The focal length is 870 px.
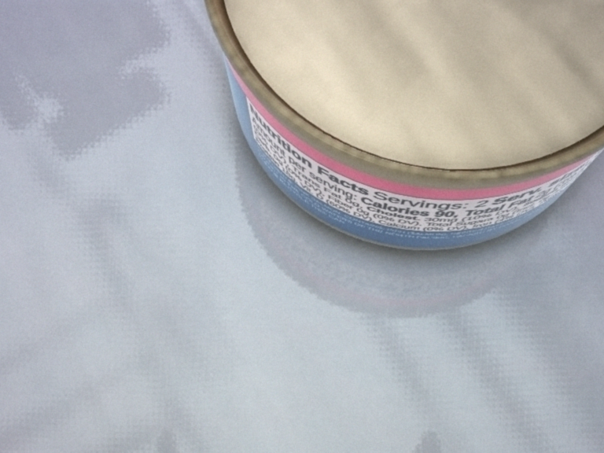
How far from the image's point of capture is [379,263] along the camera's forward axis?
17.5 centimetres

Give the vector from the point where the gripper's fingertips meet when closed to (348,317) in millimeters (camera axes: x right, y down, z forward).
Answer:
(9, 15, 88)

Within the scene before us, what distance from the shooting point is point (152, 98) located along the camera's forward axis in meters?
0.187

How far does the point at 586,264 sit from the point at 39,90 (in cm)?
12.0

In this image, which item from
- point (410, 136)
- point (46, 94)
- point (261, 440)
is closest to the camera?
point (410, 136)

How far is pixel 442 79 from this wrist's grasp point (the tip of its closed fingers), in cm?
6.8

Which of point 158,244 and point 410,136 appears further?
point 158,244

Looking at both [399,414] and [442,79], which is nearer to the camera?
[442,79]

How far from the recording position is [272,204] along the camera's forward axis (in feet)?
0.587

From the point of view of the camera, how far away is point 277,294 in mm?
173

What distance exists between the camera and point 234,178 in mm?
181

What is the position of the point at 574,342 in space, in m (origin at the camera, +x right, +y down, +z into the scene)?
(0.053, 0.023, 0.170)

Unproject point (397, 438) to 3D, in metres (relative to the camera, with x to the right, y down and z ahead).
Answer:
(0.018, 0.040, 0.164)

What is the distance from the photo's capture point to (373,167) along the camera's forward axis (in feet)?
0.437

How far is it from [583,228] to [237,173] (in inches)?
2.84

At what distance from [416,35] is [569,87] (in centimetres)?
2.6

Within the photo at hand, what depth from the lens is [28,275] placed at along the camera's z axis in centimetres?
17.4

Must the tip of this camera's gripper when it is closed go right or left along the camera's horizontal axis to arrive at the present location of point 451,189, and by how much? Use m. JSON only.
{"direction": "right", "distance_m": 0.024}

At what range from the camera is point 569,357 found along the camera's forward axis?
6.65 inches

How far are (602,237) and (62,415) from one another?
0.112 meters

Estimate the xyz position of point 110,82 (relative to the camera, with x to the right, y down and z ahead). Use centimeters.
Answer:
(-4.1, -3.1, 18.8)

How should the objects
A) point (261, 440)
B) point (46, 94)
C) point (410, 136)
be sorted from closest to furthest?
point (410, 136), point (261, 440), point (46, 94)

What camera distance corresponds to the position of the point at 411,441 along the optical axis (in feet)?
0.537

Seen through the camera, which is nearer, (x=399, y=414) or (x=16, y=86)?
(x=399, y=414)

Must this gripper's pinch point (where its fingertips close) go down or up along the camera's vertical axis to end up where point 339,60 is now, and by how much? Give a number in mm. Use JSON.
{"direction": "up", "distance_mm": 30}

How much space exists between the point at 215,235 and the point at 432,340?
0.048m
